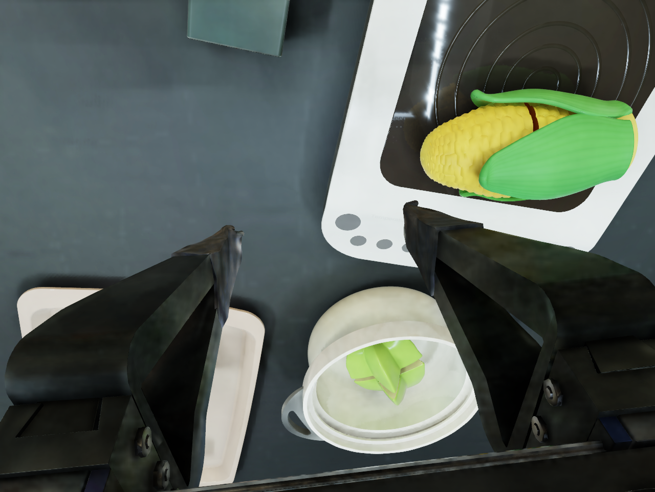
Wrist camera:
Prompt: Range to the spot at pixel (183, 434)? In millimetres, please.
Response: 103 mm, roughly.

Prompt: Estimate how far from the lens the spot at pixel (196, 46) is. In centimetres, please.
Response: Looks like 20.2 cm.

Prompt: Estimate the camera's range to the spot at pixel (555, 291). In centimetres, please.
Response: 7.7 cm, roughly.

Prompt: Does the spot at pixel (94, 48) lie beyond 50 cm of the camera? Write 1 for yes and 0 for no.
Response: 0

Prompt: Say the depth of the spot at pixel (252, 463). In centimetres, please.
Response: Roughly 39.9 cm.

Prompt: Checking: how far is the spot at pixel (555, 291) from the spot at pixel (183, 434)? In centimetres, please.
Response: Estimated: 8.6 cm.

